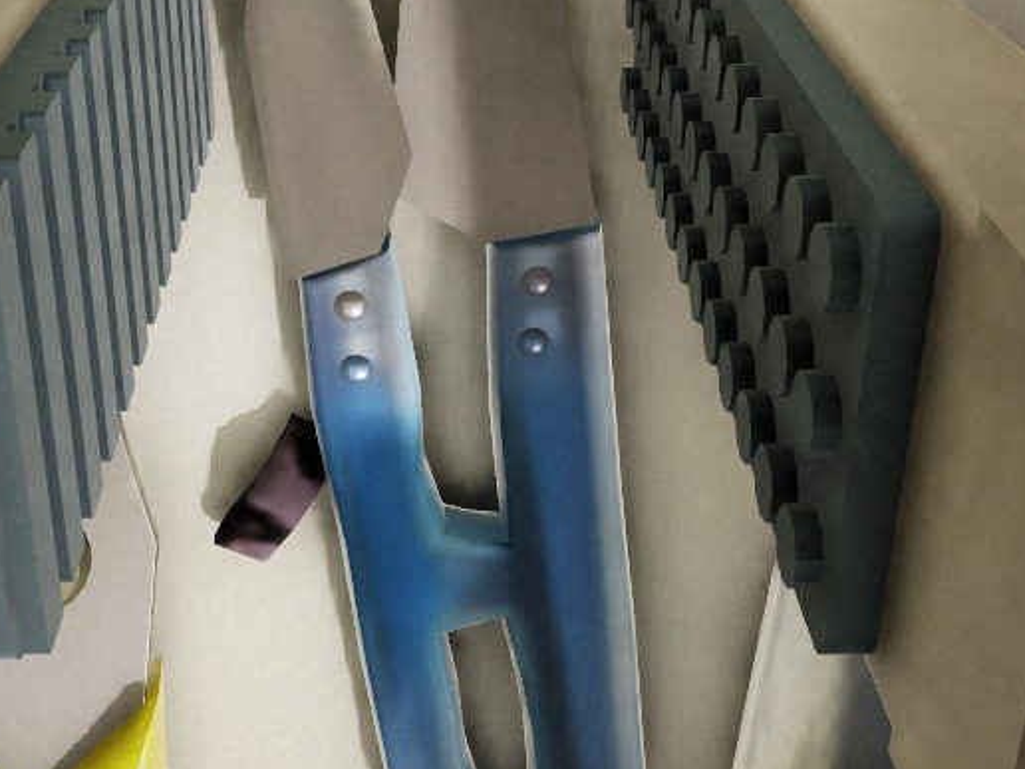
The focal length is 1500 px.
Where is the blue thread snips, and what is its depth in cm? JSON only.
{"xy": [404, 549], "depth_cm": 12.1}
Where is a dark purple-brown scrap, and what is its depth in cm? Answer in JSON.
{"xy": [289, 463], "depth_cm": 12.1}
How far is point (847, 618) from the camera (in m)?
0.055
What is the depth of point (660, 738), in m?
0.136
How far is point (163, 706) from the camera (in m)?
0.132
